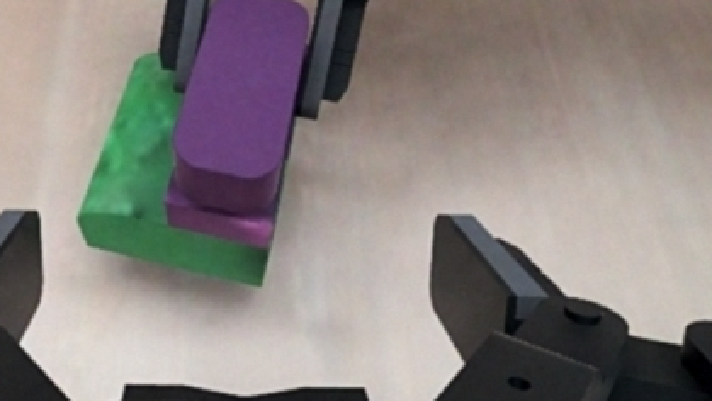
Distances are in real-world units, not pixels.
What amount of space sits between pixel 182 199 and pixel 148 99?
51 mm

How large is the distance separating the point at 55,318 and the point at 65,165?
0.06 metres

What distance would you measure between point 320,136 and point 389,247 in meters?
0.05

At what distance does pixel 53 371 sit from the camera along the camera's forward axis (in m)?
0.23

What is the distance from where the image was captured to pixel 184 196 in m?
0.18

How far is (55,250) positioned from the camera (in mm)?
241

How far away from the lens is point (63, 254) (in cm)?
24.1

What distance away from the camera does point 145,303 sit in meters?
0.24

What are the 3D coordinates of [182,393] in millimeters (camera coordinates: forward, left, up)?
(87, 23, -24)

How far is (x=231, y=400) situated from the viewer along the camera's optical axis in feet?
0.29

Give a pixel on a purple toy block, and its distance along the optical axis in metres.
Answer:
(245, 55), 0.175 metres

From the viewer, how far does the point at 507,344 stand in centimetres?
9.4

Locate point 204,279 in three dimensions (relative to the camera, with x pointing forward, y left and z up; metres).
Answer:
(0.249, 0.058, -0.029)

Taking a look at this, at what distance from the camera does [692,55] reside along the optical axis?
335mm

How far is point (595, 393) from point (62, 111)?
0.775 feet
